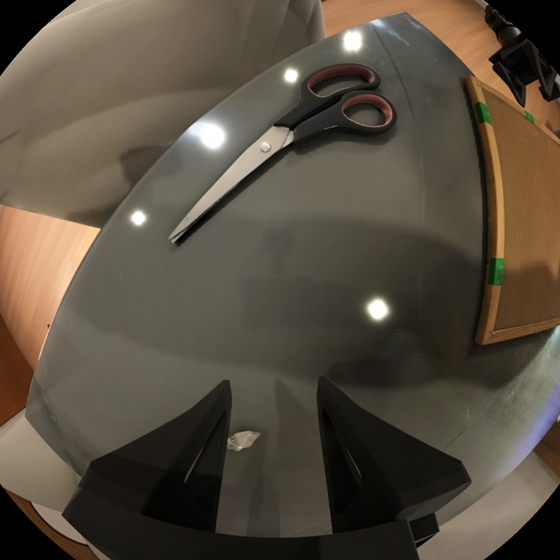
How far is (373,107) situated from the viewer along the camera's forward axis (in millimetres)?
146

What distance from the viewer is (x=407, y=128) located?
14.9cm

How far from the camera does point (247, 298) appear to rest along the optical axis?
0.554ft

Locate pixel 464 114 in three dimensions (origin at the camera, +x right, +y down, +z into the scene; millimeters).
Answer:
(181, -162, 143)

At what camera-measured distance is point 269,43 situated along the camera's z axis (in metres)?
0.18

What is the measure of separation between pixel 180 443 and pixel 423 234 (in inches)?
7.70

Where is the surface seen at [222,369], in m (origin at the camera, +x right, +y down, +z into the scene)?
(-0.046, 0.071, 0.177)

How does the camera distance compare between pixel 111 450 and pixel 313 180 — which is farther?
pixel 111 450

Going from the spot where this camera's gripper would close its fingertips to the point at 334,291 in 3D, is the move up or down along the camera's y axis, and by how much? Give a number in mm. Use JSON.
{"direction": "up", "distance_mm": 43}

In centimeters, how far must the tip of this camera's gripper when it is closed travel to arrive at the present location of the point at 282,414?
10.4

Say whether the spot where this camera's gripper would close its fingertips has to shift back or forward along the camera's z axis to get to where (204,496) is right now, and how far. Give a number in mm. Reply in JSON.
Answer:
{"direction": "back", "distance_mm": 43}

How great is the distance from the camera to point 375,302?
170 mm

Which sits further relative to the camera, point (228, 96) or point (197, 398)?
point (197, 398)

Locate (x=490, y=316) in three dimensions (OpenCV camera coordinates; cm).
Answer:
(19.3, 3.4, 15.7)

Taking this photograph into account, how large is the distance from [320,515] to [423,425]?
20.4cm

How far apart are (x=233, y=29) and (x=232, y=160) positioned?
16.8 cm

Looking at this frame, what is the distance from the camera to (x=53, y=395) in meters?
0.19

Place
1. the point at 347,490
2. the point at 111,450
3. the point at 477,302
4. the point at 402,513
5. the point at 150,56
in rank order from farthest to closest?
the point at 111,450 → the point at 477,302 → the point at 150,56 → the point at 347,490 → the point at 402,513

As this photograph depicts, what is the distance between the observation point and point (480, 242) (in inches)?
6.40

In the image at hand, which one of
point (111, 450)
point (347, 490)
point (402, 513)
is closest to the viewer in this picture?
point (402, 513)

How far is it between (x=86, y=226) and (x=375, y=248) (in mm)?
1343

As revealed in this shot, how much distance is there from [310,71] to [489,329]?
277 millimetres

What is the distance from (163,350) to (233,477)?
0.17 metres

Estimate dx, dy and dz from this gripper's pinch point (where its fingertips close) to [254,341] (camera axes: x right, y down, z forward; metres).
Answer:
(-0.016, -0.005, 0.070)

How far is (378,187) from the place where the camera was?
0.16m

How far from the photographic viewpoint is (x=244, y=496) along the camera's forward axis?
208 mm

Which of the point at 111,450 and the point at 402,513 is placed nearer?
the point at 402,513
